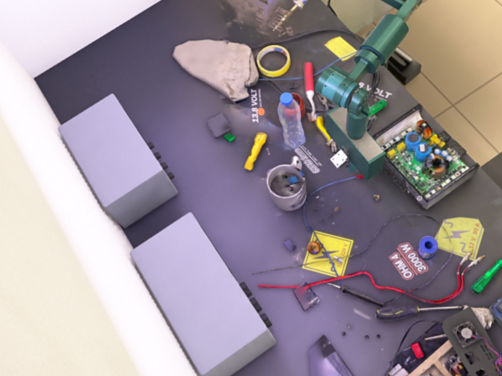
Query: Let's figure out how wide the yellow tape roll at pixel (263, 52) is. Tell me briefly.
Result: About 0.09 m.
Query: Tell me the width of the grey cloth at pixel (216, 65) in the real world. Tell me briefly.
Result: 0.14 m wide.
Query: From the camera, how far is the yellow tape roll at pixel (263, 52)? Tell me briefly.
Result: Maybe 1.77 m.
